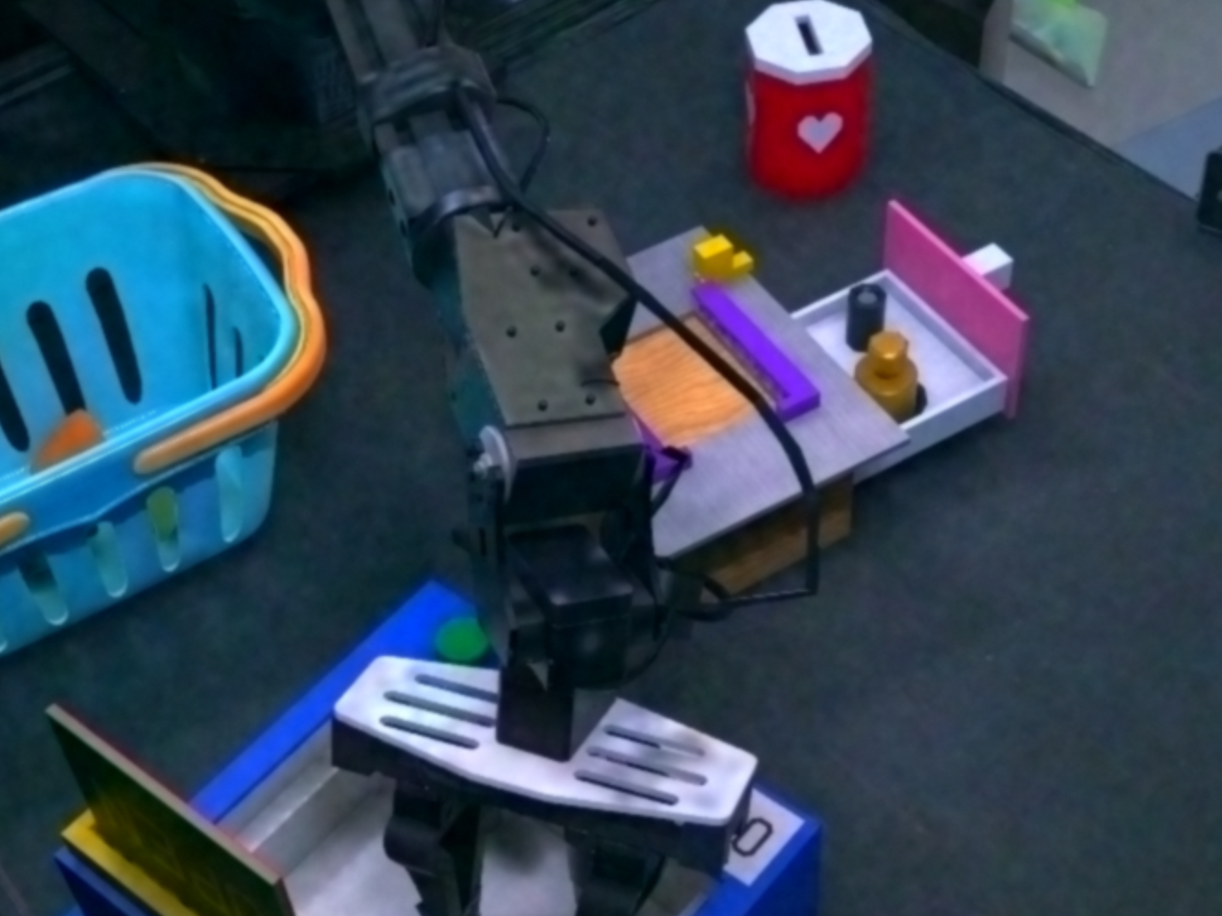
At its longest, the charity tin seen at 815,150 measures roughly 0.107 meters.
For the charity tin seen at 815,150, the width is 0.068 meters.
